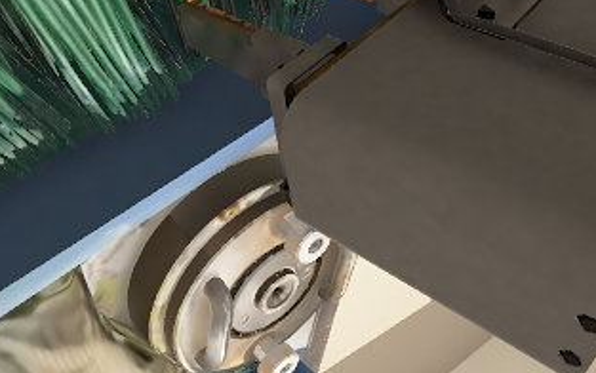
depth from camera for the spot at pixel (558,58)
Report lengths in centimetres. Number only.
13.0
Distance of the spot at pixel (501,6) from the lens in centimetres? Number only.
14.4
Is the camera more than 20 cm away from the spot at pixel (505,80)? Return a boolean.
False
